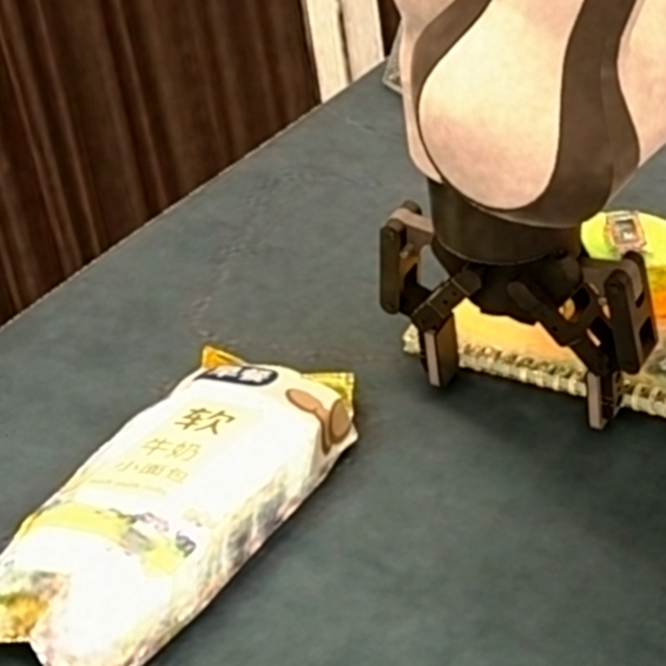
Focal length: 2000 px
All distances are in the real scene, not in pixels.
The direct distance between the point at (288,7) and the point at (348,48) works out to 85 mm.
In this image, the depth of the point at (348,48) is roughly 1880 mm.
Relative to the camera, the point at (63,295) sits at a depth of 1185 mm.
The point at (288,7) has a depth from the camera of 1822 mm.
The estimated depth of the point at (474,138) from the camera is 771 mm.
The front-to-back separation from the point at (604,166) back to the point at (427,440) is 282 mm.
The distance separating the point at (474,138) and the point at (427,440) is roughly 305 mm.
Seen from the camera, the point at (58,454) lies at a depth of 1074 mm.
